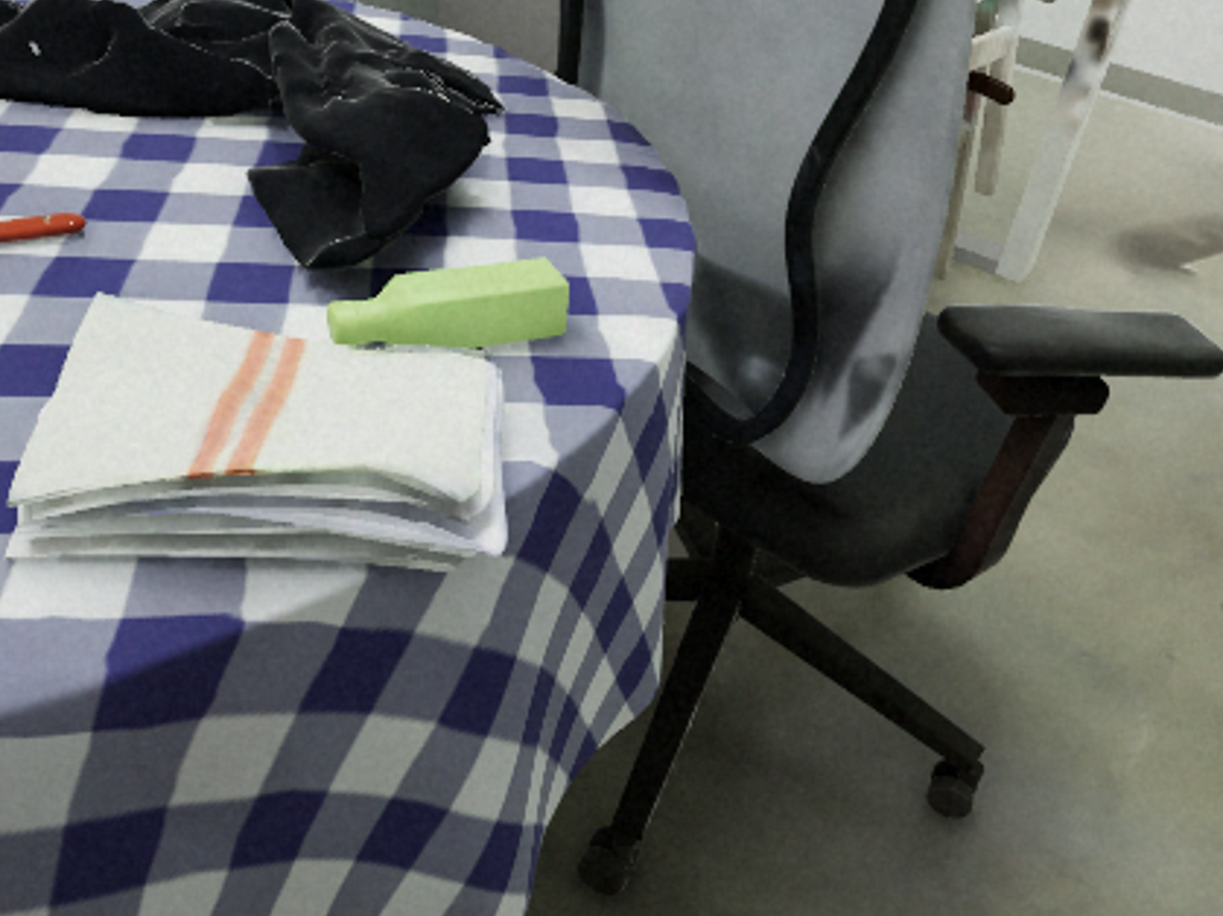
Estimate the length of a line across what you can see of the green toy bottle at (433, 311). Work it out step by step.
Real size: about 12.1 cm
Edge pixels: (327, 324), (568, 295)
Size in pixels = sqrt((568 - 327)^2 + (324 - 295)^2) = 243 px
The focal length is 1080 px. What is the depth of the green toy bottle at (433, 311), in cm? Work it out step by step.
Distance = focal length * real size / size in pixels = 1080 * 12.1 / 243 = 53.8 cm
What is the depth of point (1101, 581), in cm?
165.4
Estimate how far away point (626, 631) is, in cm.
66.6
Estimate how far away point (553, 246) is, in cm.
65.7
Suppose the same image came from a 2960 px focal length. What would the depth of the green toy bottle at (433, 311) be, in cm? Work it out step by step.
Distance = focal length * real size / size in pixels = 2960 * 12.1 / 243 = 147.4 cm
